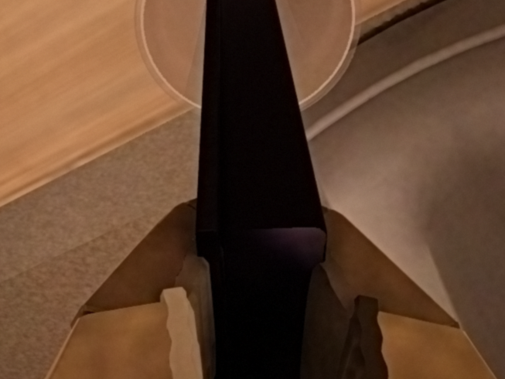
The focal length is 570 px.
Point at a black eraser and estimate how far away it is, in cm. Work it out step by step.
Position in the image: (269, 280)
Edges: (197, 191), (318, 191)
Size in pixels = 318 - 197 = 121 px
Actual size ≈ 2.3 cm
Distance = focal length × actual size / size in pixels = 570 × 2.3 / 121 = 10.8 cm
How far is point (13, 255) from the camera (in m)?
1.13
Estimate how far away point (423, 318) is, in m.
0.09
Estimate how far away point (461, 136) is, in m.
0.63
